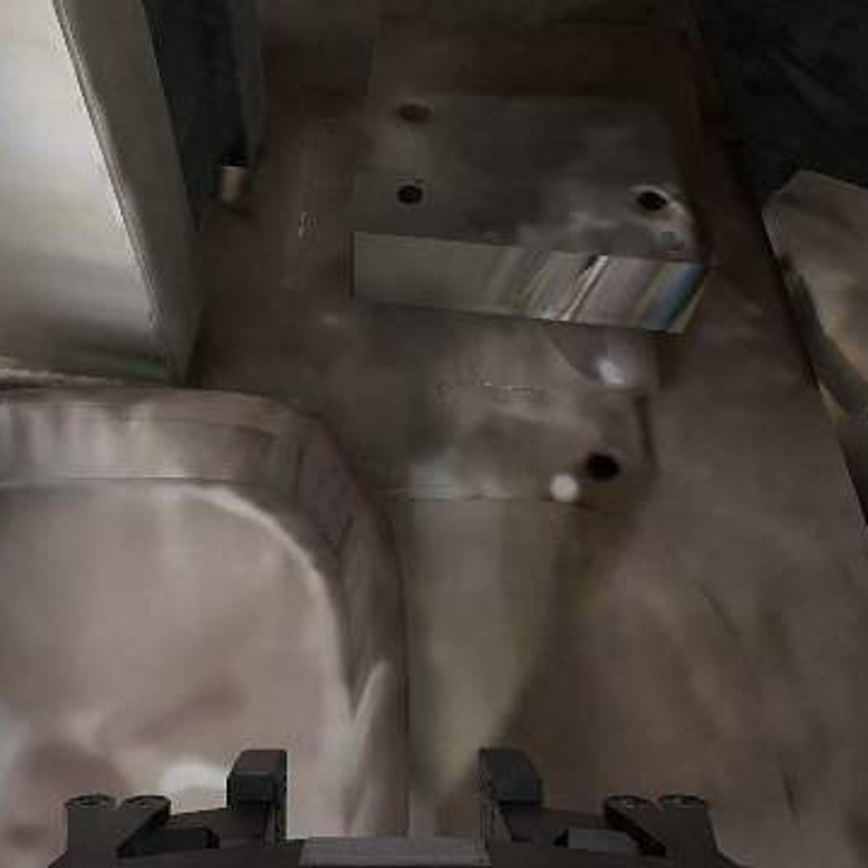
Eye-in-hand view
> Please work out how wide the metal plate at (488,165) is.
11.3 centimetres
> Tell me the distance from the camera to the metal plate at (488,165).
28.2 centimetres
